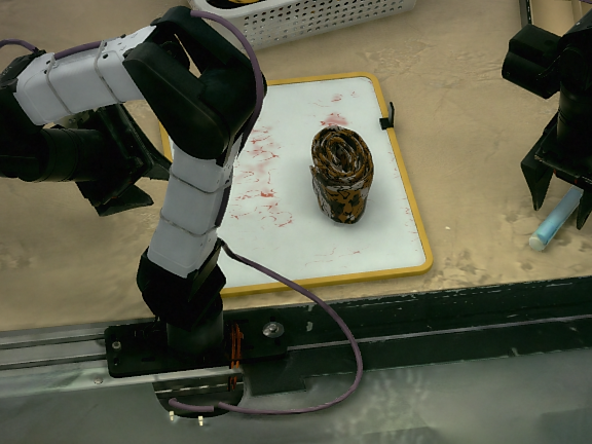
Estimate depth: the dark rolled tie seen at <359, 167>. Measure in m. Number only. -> 2.04
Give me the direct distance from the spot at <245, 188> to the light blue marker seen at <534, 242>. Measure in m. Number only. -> 0.36
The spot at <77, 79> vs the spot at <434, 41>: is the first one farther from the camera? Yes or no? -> no
